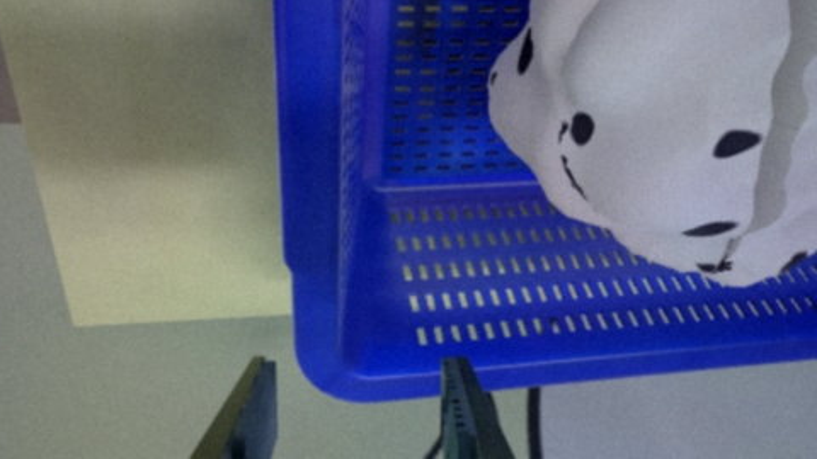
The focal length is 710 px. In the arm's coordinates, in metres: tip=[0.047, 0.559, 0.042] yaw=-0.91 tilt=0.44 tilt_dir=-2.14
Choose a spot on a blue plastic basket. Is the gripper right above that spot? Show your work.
Blue plastic basket: at (312, 28)
Spot straight below the gripper: (335, 260)
Offset right in the picture ~ -0.004 m
Offset up in the picture ~ 0.085 m
Picture right, in the arm's axes = (cos(yaw), sin(yaw)) = (cos(-0.91), sin(-0.91)) = (0.614, -0.790)
Picture up, in the arm's axes = (-sin(yaw), cos(yaw)) = (0.790, 0.614)
Move = offset right * picture right + offset up * picture up = -0.004 * (0.614, -0.790) + 0.085 * (0.790, 0.614) = (0.065, 0.055) m
Target = tip + move = (0.047, 0.559) + (0.065, 0.055) = (0.112, 0.614) m
Distance to move = sqrt(0.065**2 + 0.055**2) = 0.085 m
Lined up (within 0.02 m)? 0.085 >= 0.02, so no
